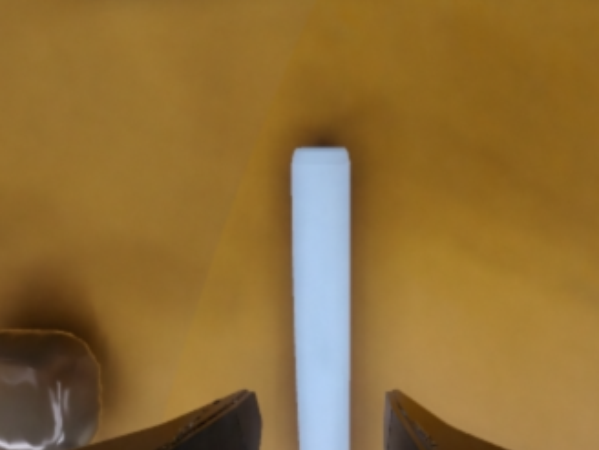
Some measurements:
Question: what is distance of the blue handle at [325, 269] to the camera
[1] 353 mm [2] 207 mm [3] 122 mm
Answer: 3

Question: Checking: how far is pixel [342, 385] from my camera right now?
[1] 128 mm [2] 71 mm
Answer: 1

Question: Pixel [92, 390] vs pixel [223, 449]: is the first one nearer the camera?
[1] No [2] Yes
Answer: 1

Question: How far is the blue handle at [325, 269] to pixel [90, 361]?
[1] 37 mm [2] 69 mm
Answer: 2

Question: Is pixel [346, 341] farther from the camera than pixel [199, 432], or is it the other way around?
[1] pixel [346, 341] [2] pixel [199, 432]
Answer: 1

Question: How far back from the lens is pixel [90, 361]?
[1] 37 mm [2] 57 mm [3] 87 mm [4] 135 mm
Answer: 4

